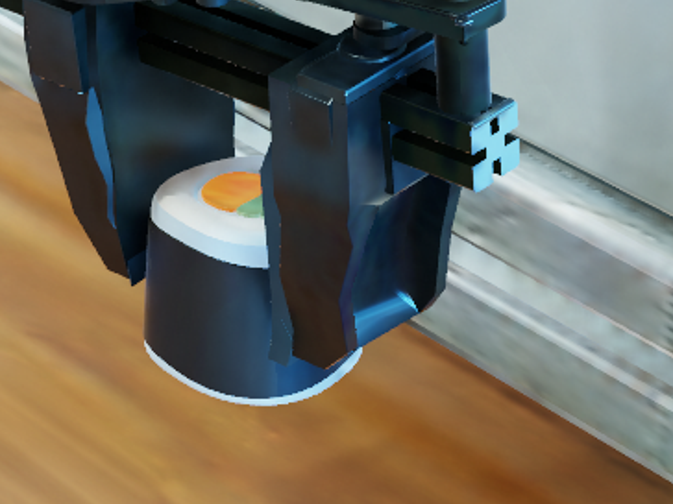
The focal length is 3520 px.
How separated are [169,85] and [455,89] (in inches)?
2.62

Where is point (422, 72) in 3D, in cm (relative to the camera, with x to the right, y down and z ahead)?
(1.2, -2.6, 51.0)

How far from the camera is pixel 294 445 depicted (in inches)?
23.41

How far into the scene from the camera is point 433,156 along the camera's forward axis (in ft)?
1.650

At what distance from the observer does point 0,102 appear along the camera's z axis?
728 millimetres

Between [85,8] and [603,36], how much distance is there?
9.9 cm

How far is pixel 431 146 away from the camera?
50.4 centimetres

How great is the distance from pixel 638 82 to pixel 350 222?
8.9 centimetres

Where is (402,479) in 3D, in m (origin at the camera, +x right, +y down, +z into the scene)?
(0.011, 0.038, 0.585)

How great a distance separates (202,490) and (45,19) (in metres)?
0.090

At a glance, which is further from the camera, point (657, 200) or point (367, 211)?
point (657, 200)

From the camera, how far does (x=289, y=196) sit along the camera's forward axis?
1.694 ft

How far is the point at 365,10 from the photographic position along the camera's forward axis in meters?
0.496

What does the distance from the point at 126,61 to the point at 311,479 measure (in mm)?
86

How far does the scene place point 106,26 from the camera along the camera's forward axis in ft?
1.746

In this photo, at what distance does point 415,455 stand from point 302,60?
10.3cm

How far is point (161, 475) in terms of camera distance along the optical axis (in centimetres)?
58.3

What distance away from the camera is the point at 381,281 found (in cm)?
53.8

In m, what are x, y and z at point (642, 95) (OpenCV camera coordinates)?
(0.050, -0.026, 0.582)

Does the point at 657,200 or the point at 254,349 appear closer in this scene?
the point at 254,349
